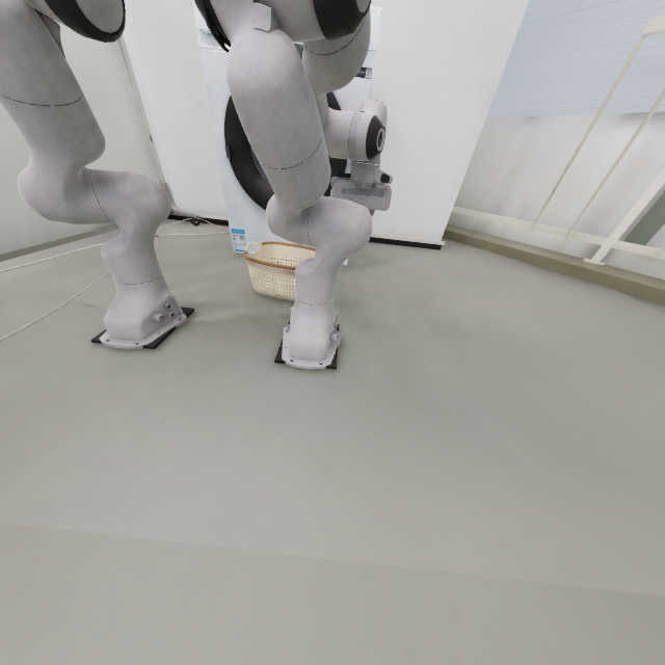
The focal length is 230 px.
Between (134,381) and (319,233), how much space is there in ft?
1.815

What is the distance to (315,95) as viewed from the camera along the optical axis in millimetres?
454

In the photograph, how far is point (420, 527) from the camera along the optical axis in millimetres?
372

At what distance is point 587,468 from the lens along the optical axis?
18.74 inches

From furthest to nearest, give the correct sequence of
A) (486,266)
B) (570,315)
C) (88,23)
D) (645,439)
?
(486,266) → (570,315) → (645,439) → (88,23)

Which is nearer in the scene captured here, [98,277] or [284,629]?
[284,629]

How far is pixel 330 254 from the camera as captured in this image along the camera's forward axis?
1.687ft

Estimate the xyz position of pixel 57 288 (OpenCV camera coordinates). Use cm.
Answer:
(-99.0, -15.9, 82.1)

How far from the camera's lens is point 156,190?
539 mm

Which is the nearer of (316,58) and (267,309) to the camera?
(316,58)

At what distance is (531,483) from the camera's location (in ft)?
1.447

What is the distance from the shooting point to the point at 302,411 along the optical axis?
20.40 inches

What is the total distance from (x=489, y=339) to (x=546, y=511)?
54.1cm

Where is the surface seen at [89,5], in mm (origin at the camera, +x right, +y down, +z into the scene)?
(-324, -436, 304)

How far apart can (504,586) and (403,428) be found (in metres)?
0.251

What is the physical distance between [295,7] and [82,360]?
2.610ft

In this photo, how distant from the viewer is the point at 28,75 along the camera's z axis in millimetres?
327
